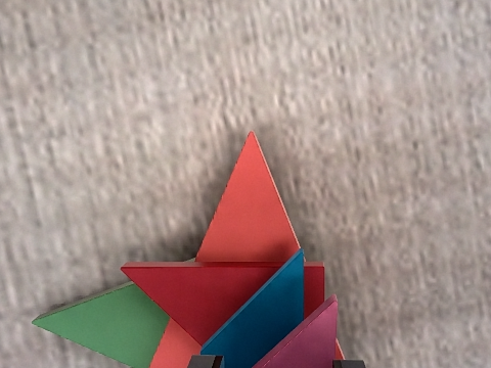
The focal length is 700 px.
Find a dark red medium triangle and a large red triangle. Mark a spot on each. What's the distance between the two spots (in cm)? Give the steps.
Dark red medium triangle: at (199, 305), depth ≈ 17.4 cm
Large red triangle: at (260, 221), depth ≈ 17.8 cm
Offset across the image ≈ 2.5 cm
Depth offset = 17.8 - 17.4 = 0.4 cm
Straight-line distance = √(offset across the image² + depth offset²) = √(2.5² + 0.4²) = 2.5 cm
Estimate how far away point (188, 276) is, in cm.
17.4
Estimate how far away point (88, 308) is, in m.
0.19
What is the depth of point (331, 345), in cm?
15.1
